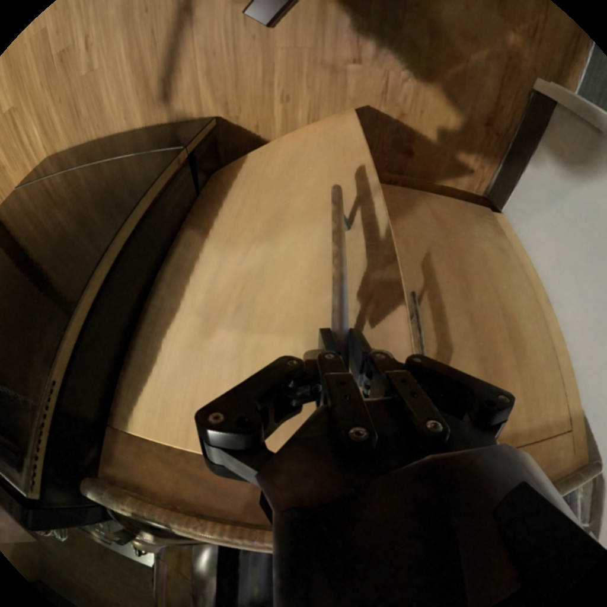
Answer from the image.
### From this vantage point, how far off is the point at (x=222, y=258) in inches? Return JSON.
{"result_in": 13.8}

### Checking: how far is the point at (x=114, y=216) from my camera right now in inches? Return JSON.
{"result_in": 13.5}

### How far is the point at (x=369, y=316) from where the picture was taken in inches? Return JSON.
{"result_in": 7.9}

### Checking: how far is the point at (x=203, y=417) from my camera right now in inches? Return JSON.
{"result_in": 3.1}

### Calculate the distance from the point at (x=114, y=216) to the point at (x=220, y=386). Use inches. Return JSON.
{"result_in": 13.1}

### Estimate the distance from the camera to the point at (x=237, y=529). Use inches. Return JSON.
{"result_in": 8.7}

